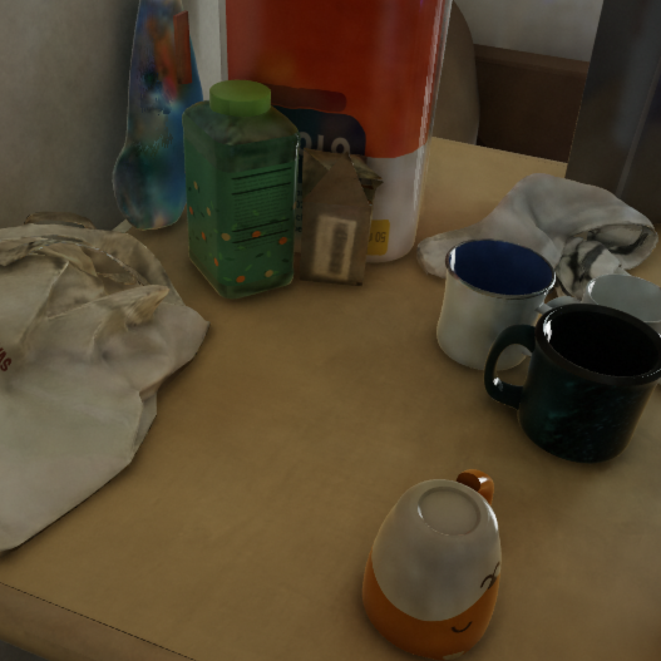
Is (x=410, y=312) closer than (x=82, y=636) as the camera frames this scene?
No

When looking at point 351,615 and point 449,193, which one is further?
point 449,193

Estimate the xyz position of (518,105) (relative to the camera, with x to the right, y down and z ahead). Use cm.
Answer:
(41.4, -49.4, 173.5)

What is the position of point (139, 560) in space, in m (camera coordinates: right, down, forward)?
(-0.131, 0.158, 0.527)

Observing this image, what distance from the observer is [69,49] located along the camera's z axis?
0.761 meters

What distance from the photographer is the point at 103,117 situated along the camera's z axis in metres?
0.843

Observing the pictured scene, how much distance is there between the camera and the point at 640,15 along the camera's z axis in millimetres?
846

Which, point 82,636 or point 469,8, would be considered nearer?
point 82,636

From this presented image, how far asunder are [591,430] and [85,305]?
41.7cm

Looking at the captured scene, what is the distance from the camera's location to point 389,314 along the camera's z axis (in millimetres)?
783

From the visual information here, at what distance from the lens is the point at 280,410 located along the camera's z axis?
0.657m

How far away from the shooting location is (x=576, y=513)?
59.0 cm

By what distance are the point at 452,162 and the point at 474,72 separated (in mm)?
706

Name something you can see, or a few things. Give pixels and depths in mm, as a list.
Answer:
- dark green mug (592, 417): 601 mm
- cream cloth bag (31, 333): 605 mm
- green bottle (262, 198): 730 mm

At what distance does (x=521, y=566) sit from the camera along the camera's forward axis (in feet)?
1.793

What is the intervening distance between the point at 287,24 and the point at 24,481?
18.30 inches

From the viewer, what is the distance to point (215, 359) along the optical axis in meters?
0.706

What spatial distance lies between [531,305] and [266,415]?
24.8 centimetres
